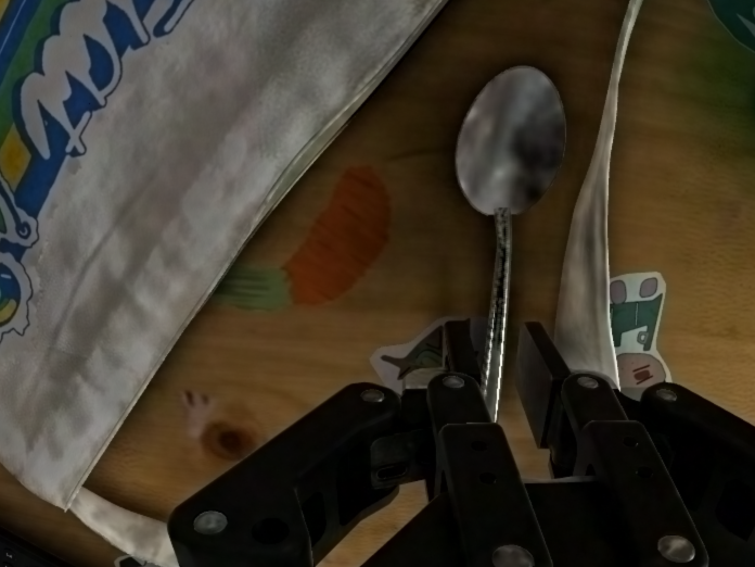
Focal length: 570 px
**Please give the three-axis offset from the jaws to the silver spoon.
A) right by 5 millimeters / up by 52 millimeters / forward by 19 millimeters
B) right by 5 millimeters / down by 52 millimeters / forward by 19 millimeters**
A)

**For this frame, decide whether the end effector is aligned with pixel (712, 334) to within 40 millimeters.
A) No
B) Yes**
A)

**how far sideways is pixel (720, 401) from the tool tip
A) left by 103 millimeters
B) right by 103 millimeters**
B)

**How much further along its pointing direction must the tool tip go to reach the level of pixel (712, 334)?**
19 millimeters.

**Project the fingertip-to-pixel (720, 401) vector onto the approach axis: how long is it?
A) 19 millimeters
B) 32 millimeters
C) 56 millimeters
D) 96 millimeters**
A)

